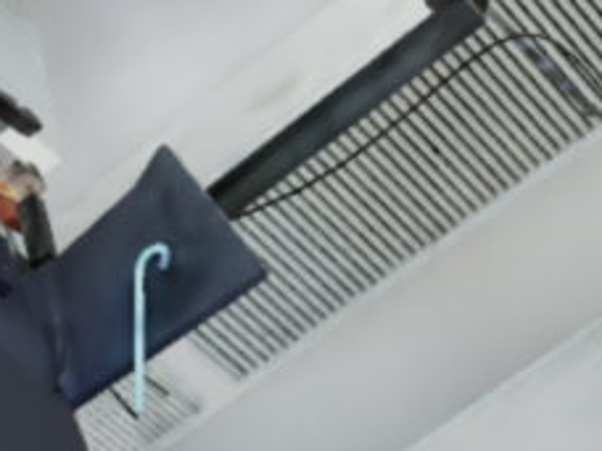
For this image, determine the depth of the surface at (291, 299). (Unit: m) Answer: 3.25 m
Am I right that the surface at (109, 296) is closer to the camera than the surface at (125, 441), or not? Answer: yes
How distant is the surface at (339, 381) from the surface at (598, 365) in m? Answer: 0.43 m
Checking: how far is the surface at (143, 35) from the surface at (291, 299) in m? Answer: 0.44 m
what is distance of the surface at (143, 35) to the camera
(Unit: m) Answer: 3.12 m
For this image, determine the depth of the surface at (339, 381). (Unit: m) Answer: 3.59 m
